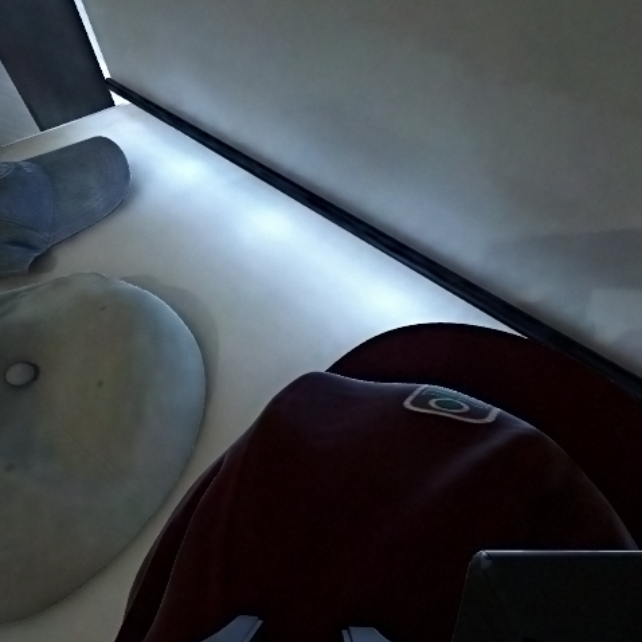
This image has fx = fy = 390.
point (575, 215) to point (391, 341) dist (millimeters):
135
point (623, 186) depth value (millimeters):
185
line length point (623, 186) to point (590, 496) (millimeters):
154
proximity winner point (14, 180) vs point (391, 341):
point (391, 341)
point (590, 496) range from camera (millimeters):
123
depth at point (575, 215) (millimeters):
211
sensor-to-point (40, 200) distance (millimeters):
377
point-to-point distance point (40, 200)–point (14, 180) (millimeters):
29
